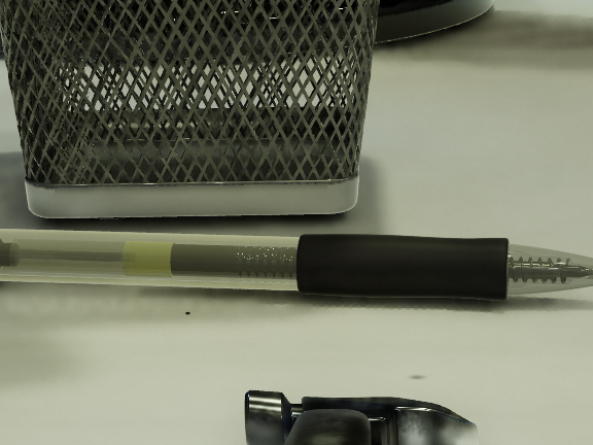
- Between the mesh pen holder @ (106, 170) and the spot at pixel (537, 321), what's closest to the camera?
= spot at pixel (537, 321)
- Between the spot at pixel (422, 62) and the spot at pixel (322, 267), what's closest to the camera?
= spot at pixel (322, 267)
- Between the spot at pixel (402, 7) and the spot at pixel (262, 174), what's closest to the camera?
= spot at pixel (262, 174)
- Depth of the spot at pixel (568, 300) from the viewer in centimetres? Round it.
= 36
